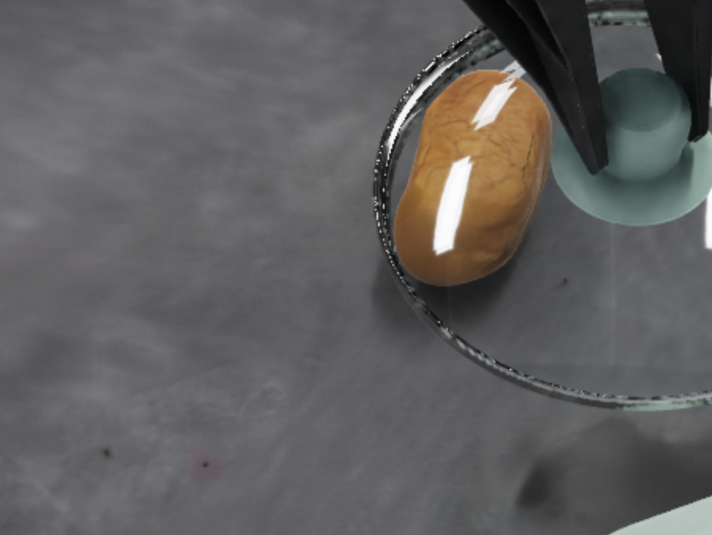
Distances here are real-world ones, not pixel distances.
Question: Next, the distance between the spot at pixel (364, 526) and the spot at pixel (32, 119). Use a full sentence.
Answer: The real-world distance between the spot at pixel (364, 526) and the spot at pixel (32, 119) is approximately 24 centimetres.

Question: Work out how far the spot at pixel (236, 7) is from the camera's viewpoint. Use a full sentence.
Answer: From the look of it, the spot at pixel (236, 7) is 123 centimetres from the camera.

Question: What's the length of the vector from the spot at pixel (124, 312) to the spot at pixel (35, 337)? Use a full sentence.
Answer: Measured point to point, the spot at pixel (124, 312) and the spot at pixel (35, 337) are 4 centimetres apart.

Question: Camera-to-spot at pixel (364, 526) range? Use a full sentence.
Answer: From the lens, the spot at pixel (364, 526) is about 107 centimetres away.

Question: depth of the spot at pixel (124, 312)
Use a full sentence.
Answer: The depth of the spot at pixel (124, 312) is 113 centimetres.

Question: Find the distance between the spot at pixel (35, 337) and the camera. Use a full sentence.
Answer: In camera coordinates, the spot at pixel (35, 337) has a depth of 113 centimetres.

